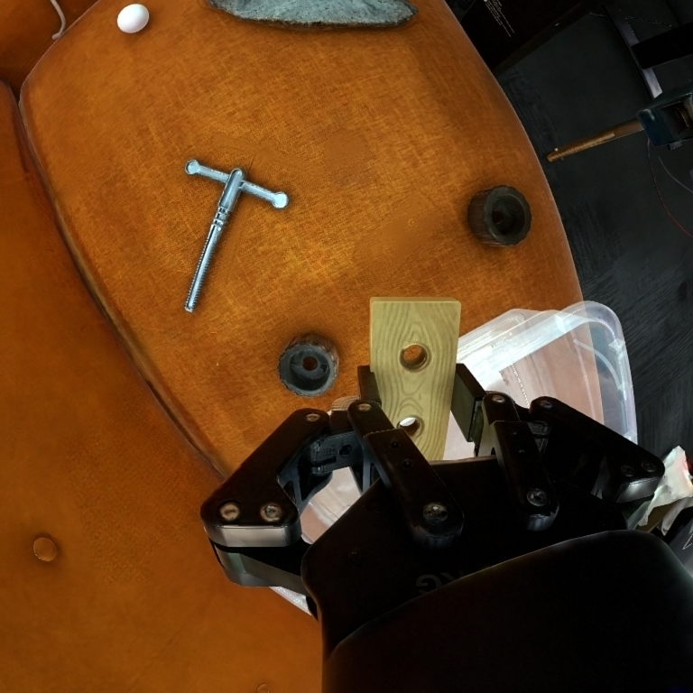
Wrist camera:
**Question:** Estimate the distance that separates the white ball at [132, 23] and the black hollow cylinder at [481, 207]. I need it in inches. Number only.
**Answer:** 16.4

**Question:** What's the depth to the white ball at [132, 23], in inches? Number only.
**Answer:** 8.3

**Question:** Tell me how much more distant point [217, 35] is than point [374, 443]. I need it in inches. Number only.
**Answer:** 6.1

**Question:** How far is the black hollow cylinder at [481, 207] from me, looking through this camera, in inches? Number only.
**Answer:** 11.5

